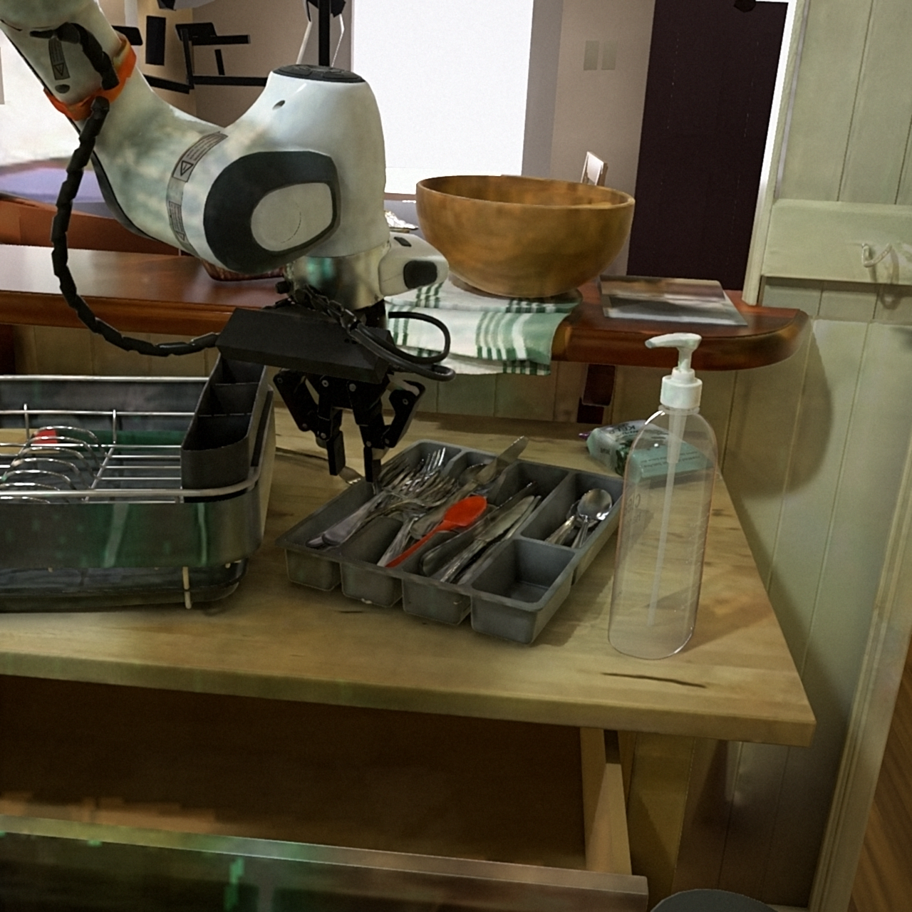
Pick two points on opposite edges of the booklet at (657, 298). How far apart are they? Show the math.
Actual size ≈ 17.5 cm
Edges: (599, 295), (733, 303)
Size in pixels = √((733 - 599)² + (303 - 295)²) = 134 px
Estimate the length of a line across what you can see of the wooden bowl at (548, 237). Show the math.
Actual size ≈ 25.0 cm
Edges: (421, 230), (624, 243)
Size in pixels = √((624 - 421)² + (243 - 230)²) = 203 px
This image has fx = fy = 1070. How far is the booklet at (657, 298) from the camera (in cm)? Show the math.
Distance = focal length · actual size / size in pixels = 1070 · 17.5 / 134 = 139.7 cm
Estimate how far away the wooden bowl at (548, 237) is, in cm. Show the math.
Distance = focal length · actual size / size in pixels = 1070 · 25.0 / 203 = 131.8 cm
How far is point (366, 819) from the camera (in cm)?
102.2
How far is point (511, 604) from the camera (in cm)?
87.7
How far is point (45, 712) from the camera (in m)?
1.155
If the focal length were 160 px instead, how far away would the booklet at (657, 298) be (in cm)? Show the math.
Distance = focal length · actual size / size in pixels = 160 · 17.5 / 134 = 20.9 cm
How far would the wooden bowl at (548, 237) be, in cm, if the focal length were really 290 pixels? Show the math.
Distance = focal length · actual size / size in pixels = 290 · 25.0 / 203 = 35.7 cm
